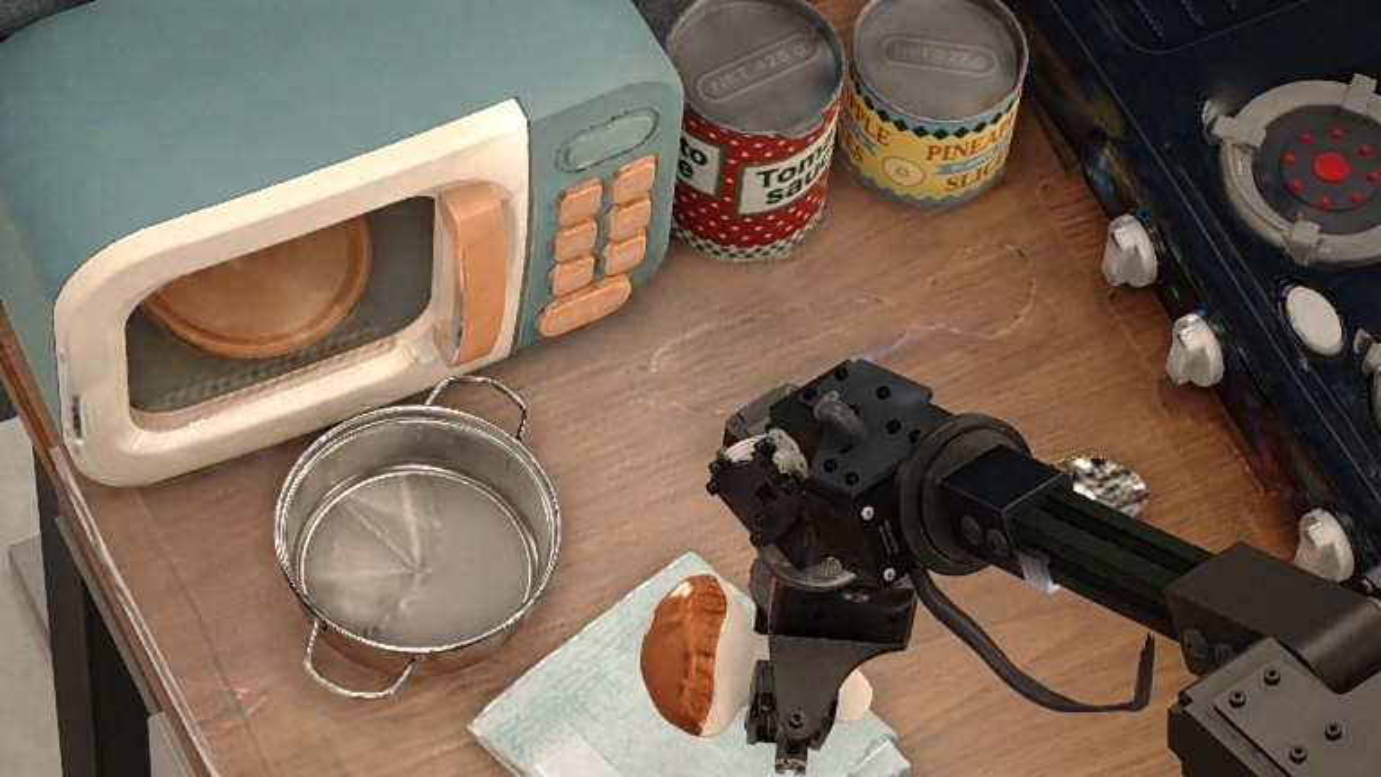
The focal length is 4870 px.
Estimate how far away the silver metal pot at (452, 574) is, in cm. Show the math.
Real size ≈ 10.1 cm
Opposite edges: (286, 580), (555, 492)
Size in the image = √((555 - 286)² + (580 - 492)²) = 283 px
Distance from the camera = focal length · real size / size in the image = 4870 · 10.1 / 283 = 173.8 cm
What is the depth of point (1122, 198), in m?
1.81
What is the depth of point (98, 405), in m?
1.68
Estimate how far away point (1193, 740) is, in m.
1.29
